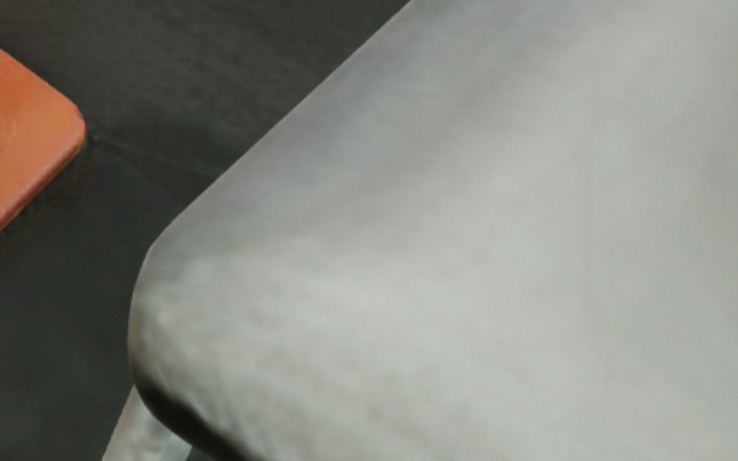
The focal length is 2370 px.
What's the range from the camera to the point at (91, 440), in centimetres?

150.9 cm.

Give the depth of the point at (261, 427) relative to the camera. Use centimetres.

104.1 cm.

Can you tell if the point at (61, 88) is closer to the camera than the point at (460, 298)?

No.

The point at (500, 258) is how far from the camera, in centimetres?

108.2 cm.

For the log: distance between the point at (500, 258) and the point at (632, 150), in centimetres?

12.0 cm.

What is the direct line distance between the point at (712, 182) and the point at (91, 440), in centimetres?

51.1 cm.

